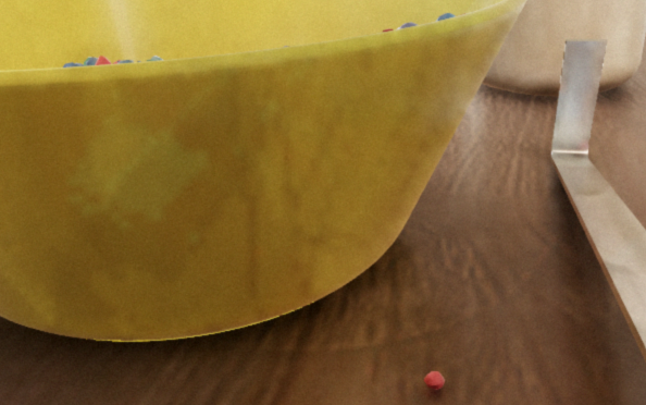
What is the distance between the camera and point (526, 53)?
Answer: Approx. 29 centimeters.
Estimate how far from the lens point (545, 335) is.
Answer: Approx. 14 centimeters.
does point (636, 256) sit closer to the lens than point (11, 108) does
True or false?
Answer: False.
How far does point (418, 82) lie from the point of view of this shot?
Answer: Approx. 11 centimeters.
